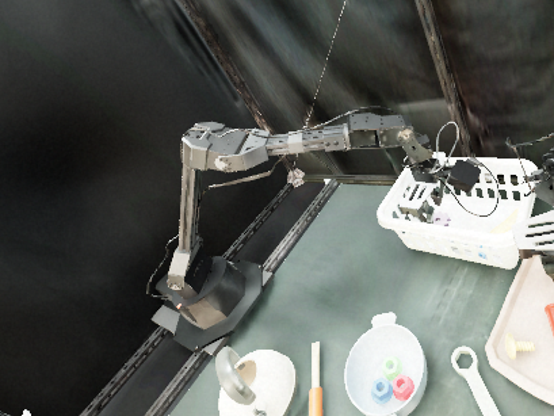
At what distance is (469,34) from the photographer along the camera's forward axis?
46.2 centimetres

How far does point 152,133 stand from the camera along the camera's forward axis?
2.924ft

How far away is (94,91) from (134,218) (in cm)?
30.2

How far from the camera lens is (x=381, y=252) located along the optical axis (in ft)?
2.324

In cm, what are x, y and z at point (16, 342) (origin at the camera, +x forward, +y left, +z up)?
(79.5, 41.5, -21.3)

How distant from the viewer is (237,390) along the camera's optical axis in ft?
1.829

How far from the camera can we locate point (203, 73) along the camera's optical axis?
3.018 ft

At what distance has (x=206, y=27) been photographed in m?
0.878

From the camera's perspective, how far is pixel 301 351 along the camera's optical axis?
66.4 centimetres

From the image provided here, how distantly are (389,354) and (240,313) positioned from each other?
339 mm

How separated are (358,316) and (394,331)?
112 mm

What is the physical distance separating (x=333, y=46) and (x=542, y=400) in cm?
69.9

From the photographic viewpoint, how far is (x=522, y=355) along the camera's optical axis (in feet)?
1.379

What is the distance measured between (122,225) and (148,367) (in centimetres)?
31.4

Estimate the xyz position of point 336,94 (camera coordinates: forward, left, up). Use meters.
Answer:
(0.770, -0.155, 0.284)

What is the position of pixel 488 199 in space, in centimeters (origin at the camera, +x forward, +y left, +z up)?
(60.1, -44.6, 1.4)

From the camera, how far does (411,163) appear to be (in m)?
0.555
